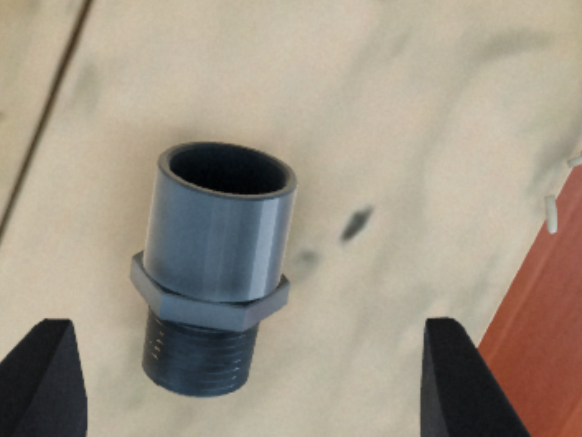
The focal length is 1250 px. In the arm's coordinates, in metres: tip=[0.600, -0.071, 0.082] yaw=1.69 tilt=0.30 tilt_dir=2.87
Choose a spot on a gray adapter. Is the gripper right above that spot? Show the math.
Gray adapter: at (231, 190)
Where the gripper would land: (216, 33)
Error right in the picture: about 0.001 m
Error up in the picture: about -0.031 m
Picture right, in the arm's axes = (cos(yaw), sin(yaw)) = (cos(1.69), sin(1.69)) = (-0.119, 0.993)
Picture up, in the arm's axes = (-sin(yaw), cos(yaw)) = (-0.993, -0.119)
Move = error right * picture right + error up * picture up = 0.001 * (-0.119, 0.993) + (-0.031) * (-0.993, -0.119) = (0.031, 0.005) m
Goal = tip + move = (0.600, -0.071) + (0.031, 0.005) = (0.631, -0.066) m
Distance to move = sqrt(0.031^2 + 0.005^2) = 0.031 m
Lined up (within 0.02 m)? 0.031 >= 0.02, so no
